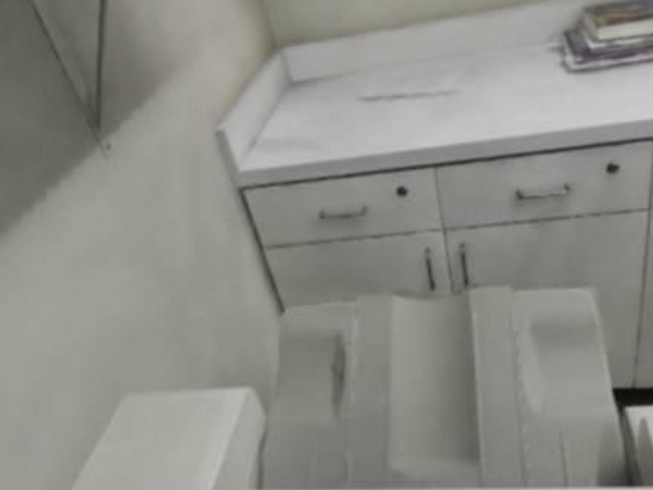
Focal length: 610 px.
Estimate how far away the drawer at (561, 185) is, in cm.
126.8
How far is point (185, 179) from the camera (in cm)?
120.4
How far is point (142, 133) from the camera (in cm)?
106.7
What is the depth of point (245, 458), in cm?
60.0
